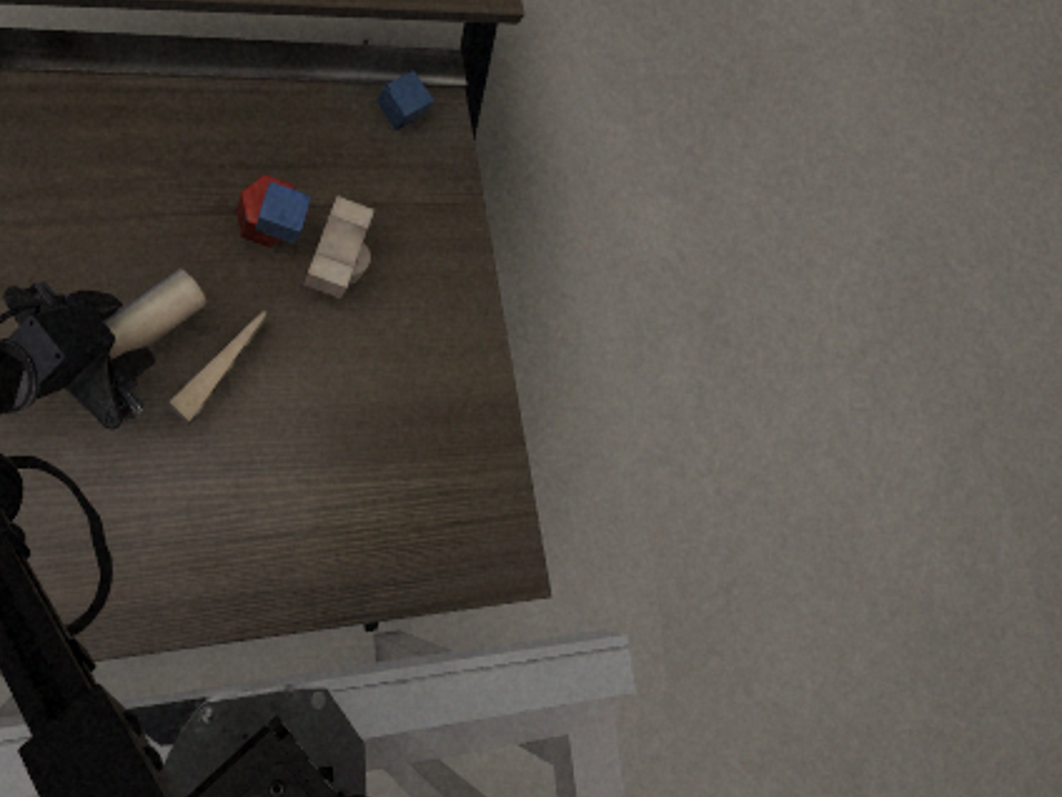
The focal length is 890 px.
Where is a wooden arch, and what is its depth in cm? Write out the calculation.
Pixel: (346, 249)
Opposite edges: (323, 291), (355, 203)
Size in the image = sqrt((355 - 323)^2 + (291 - 203)^2) = 94 px
Real size ≈ 6.6 cm
Depth = focal length * real size / size in the image = 890 * 6.6 / 94 = 62.5 cm
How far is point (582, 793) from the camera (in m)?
0.662
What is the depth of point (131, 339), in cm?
55.3
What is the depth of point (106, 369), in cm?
50.1
